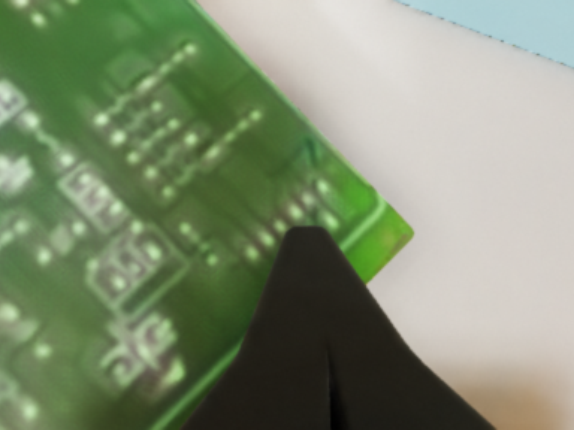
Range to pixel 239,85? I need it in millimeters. The depth is 128 mm.
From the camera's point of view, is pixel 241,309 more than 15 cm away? No.
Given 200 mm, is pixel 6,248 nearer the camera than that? Yes.
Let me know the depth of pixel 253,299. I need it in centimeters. The camera is 12.1 cm from pixel 253,299.
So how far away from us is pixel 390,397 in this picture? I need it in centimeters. 7.0 cm.
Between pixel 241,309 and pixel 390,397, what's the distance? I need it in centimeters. My estimate is 5.3 cm.
